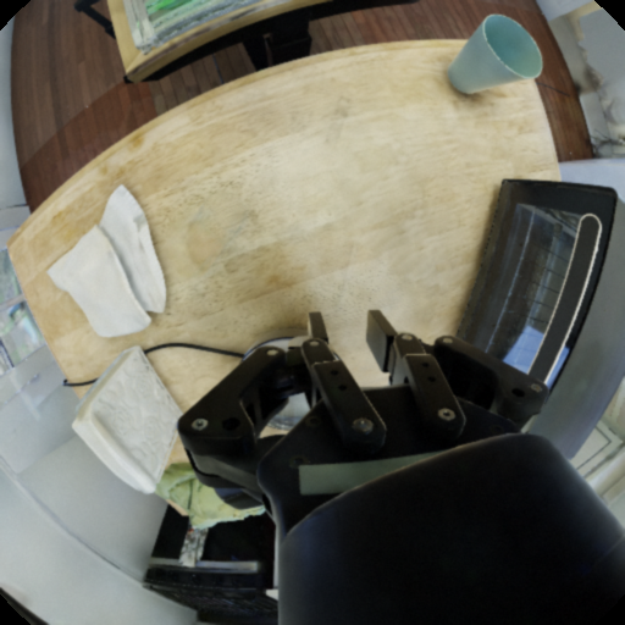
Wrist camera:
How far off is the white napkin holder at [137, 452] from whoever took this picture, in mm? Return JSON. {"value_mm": 313}
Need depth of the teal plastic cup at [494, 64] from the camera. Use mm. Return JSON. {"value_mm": 187}
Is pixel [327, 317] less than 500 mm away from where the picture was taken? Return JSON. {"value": true}
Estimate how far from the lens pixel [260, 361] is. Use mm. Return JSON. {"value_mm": 111}
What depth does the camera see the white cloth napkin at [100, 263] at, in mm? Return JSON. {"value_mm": 337}
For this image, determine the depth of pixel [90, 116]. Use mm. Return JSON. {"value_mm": 945}
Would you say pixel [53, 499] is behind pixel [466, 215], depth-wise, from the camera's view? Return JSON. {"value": true}
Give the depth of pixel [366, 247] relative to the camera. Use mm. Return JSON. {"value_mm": 376}
